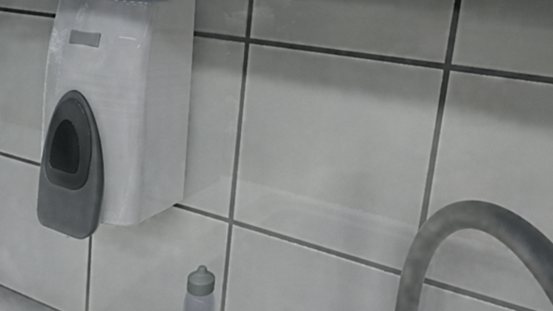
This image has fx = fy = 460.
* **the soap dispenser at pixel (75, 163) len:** 14 centimetres
